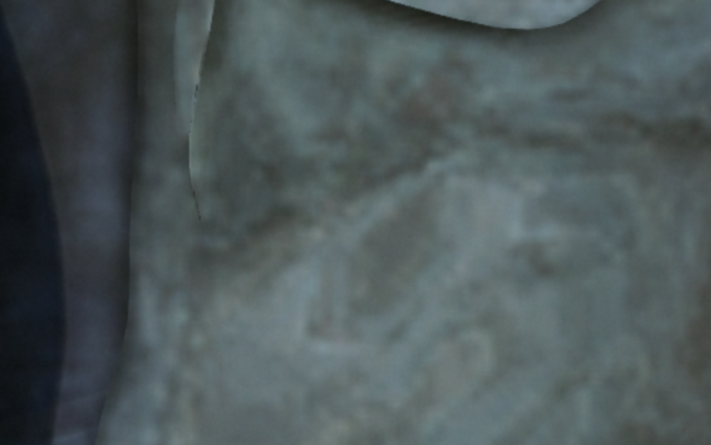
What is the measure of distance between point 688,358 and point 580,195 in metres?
0.02

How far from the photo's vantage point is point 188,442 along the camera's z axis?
0.509ft

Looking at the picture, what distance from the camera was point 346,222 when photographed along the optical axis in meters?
0.14

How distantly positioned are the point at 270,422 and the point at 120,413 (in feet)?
0.07

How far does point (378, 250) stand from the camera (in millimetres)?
141

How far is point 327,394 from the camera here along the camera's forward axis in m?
0.15

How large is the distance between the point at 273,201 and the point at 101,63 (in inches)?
1.06

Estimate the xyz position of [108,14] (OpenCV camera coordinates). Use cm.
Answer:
(-2.9, -2.4, 15.0)

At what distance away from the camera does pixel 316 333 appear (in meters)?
0.15

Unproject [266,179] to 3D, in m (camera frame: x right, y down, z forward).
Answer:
(-0.010, -0.005, 0.143)

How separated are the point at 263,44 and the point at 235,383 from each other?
40 mm

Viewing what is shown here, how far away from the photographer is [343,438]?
151 mm

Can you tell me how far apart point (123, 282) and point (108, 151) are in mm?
17

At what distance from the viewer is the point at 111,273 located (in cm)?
15.4

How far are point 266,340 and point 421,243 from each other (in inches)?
0.87

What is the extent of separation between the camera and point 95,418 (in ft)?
0.54

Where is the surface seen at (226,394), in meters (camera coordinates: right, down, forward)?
(-0.015, 0.021, 0.152)

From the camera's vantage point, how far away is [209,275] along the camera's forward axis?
0.484 ft
